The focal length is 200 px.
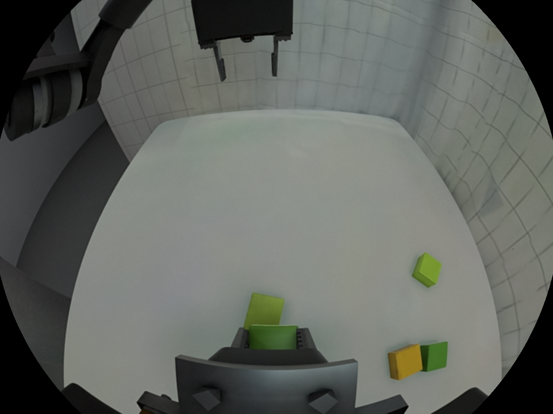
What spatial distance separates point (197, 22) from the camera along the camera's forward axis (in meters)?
0.176

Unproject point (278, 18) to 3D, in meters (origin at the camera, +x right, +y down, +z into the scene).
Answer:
(0.002, -0.266, 0.185)

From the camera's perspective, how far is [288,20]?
0.188m

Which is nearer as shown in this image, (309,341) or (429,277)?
(309,341)

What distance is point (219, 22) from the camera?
0.182 meters

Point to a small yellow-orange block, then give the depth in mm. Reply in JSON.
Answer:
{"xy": [405, 364], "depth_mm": 106}

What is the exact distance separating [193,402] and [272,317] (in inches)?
5.64

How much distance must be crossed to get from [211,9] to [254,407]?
13.72 inches

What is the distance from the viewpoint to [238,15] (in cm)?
17.7

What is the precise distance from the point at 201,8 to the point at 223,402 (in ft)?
1.150

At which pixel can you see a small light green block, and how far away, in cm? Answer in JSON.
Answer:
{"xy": [423, 269], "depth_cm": 16.1}

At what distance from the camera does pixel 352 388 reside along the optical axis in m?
0.018

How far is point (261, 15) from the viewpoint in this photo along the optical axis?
0.180 meters

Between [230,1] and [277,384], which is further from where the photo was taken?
[230,1]

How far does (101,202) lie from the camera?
1225 mm

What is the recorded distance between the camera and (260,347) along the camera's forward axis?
0.090 meters

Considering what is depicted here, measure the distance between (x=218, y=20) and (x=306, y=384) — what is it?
0.342 m

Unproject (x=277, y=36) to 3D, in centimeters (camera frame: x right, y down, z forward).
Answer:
(0.2, -25.1, 21.0)

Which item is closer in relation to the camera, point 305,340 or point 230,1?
point 305,340
